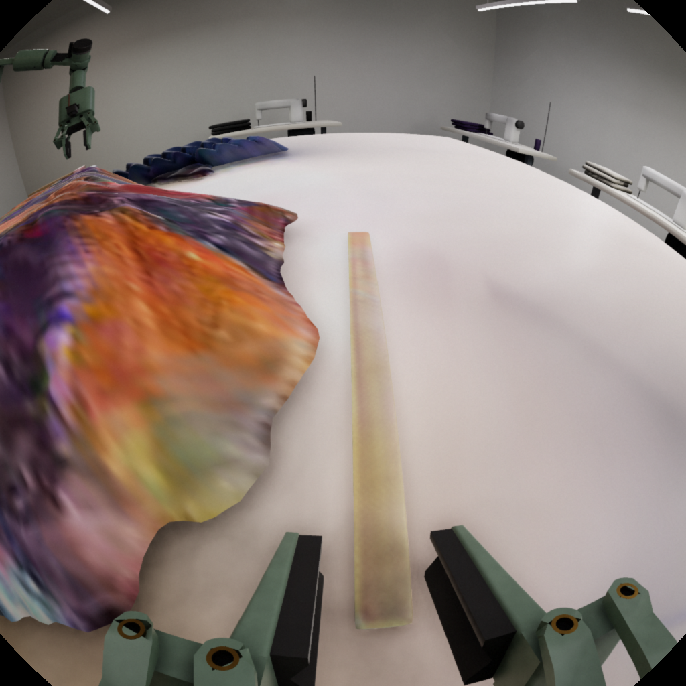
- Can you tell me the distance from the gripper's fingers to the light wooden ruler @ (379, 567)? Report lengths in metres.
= 0.012
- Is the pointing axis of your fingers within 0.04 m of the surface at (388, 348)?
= no
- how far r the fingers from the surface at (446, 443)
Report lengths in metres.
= 0.066
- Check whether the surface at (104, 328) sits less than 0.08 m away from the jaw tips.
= no
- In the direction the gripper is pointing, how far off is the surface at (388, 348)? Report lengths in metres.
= 0.091
